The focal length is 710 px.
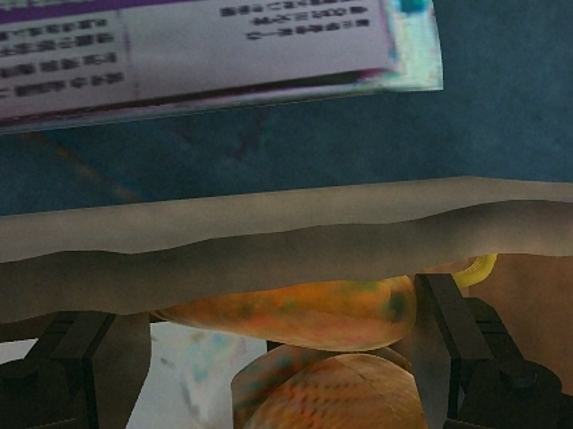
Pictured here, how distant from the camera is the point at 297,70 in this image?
0.630ft

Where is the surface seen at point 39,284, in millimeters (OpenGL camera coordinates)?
(-15, -4, -44)

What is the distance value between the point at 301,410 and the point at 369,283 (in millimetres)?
61

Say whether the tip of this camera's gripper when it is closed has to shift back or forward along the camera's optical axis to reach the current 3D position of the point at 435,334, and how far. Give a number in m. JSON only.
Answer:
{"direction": "back", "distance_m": 0.023}

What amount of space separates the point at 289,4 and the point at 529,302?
0.101 meters

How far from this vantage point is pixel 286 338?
133mm

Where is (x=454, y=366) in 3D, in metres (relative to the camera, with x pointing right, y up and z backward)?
(0.026, -0.023, -0.107)

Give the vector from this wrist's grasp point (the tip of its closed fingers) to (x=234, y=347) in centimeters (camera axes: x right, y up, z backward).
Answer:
(-1.3, -1.4, -4.6)

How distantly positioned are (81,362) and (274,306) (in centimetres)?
3.4

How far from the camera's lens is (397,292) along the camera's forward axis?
132 millimetres

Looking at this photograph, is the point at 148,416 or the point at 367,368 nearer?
the point at 148,416

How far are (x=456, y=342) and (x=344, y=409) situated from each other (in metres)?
0.067

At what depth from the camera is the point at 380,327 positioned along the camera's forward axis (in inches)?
5.11

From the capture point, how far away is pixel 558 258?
16.5 centimetres

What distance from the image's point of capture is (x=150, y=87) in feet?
0.596

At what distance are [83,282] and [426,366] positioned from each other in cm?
9.5

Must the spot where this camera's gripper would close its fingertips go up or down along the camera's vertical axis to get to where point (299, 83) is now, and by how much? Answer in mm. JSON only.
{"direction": "up", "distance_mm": 58}

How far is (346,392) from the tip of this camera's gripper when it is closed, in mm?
44

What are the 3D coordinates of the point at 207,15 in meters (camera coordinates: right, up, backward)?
(-0.020, 0.052, -0.183)

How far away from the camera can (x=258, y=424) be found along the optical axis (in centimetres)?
18.3

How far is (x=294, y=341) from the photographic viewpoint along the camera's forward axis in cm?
13.5

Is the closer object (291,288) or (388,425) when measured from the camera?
(291,288)

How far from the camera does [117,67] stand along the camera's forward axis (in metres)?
0.177

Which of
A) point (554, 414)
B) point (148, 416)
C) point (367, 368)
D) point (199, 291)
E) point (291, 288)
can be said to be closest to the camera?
point (199, 291)

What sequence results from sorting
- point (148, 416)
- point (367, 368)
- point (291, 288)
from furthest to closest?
point (367, 368) > point (148, 416) > point (291, 288)

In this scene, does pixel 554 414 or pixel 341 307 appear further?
pixel 341 307

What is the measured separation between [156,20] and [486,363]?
121 millimetres
